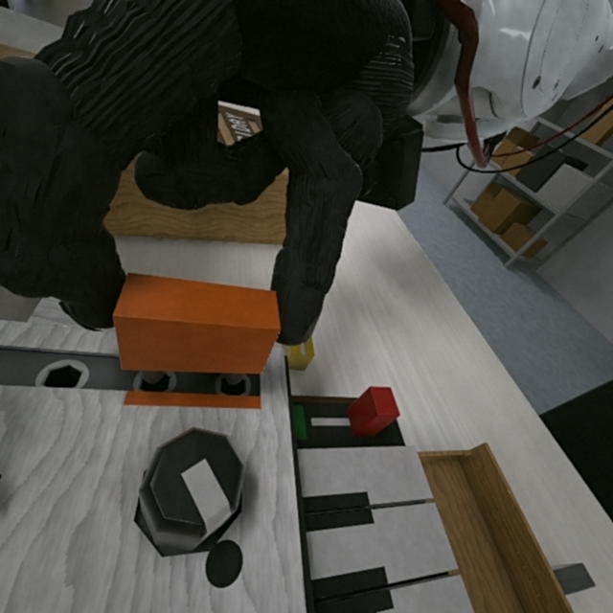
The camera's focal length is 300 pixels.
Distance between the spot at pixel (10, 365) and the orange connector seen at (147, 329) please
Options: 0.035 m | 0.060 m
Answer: 0.060 m
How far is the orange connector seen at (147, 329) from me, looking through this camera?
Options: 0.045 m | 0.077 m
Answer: 0.077 m
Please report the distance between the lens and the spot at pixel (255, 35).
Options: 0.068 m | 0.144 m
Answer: 0.068 m
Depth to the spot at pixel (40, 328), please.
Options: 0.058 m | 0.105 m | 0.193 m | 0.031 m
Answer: 0.105 m
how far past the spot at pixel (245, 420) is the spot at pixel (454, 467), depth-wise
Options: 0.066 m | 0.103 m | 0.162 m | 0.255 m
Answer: 0.103 m
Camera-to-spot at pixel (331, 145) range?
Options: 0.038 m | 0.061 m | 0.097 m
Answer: 0.097 m
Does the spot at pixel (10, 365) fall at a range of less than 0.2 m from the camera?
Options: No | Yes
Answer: Yes
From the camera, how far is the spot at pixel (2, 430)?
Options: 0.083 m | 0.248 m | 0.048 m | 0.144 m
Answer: 0.083 m
